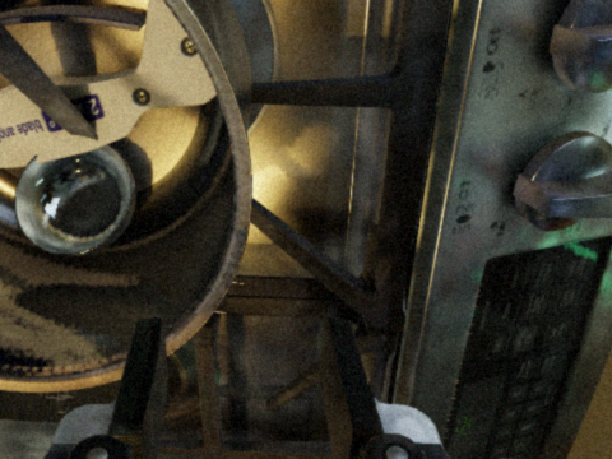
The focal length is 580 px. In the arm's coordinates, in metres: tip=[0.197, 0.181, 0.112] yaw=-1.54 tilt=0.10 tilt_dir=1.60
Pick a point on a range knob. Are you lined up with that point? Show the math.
Range knob: at (555, 182)
Where the gripper would land: (272, 95)
Error right in the picture: about 0.135 m
Error up in the picture: about -0.016 m
Picture right, in the arm's axes = (cos(yaw), sin(yaw)) = (cos(-1.54), sin(-1.54)) = (0.031, -1.000)
Picture up, in the arm's axes = (-sin(yaw), cos(yaw)) = (1.000, 0.031)
Move = error right * picture right + error up * picture up = 0.135 * (0.031, -1.000) + (-0.016) * (1.000, 0.031) = (-0.012, -0.135) m
Target = tip + move = (0.197, 0.181) + (-0.012, -0.135) = (0.185, 0.046) m
Distance to move = sqrt((-0.012)^2 + (-0.135)^2) = 0.136 m
Lined up (within 0.02 m)? 0.136 >= 0.02, so no
